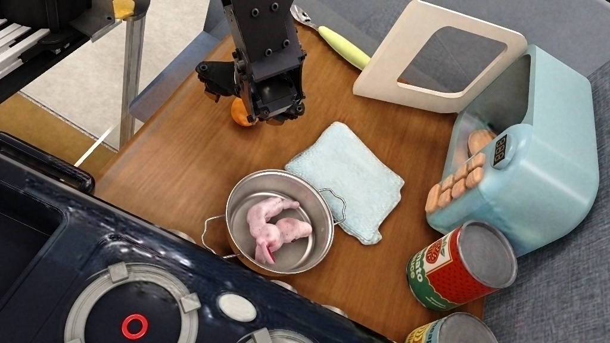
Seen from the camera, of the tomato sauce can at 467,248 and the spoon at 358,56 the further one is the spoon.
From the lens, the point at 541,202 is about 39.4 cm away.
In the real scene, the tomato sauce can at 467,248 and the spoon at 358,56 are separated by 29.5 cm, point to point.
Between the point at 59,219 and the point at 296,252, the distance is 20.2 cm.
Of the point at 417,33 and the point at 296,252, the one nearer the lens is the point at 296,252.
